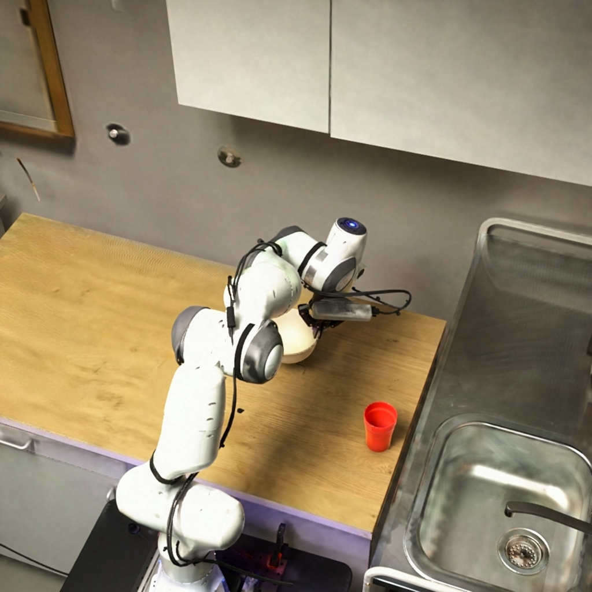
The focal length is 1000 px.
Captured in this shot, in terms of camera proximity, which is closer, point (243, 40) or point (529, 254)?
point (243, 40)

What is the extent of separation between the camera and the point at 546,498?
2378 mm

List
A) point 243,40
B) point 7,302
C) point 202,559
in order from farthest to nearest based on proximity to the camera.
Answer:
point 7,302
point 243,40
point 202,559

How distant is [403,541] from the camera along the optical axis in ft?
6.993

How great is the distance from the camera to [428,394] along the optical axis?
240.3 cm

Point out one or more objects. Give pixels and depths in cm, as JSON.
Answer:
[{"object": "sink strainer", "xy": [526, 554], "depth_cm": 230.5}, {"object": "red cup", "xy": [380, 436], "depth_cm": 222.2}, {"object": "faucet spout", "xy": [514, 506], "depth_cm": 203.8}]

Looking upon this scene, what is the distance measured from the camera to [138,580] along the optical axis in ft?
7.222

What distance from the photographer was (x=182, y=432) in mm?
1786

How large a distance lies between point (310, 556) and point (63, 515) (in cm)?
77.3

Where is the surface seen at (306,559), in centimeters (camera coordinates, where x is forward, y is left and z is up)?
(224.7, -2.4, -59.0)

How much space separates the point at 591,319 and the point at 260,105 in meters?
1.007

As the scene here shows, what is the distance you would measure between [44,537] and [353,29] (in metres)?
1.641

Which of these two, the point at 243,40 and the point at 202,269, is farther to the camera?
the point at 202,269

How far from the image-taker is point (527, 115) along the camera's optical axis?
83.88 inches

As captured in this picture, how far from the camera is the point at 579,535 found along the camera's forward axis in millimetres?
2205

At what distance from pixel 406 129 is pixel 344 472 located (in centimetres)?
78.2

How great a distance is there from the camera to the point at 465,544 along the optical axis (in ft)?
7.529

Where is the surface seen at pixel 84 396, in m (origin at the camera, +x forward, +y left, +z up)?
(2.396, 0.507, -0.240)
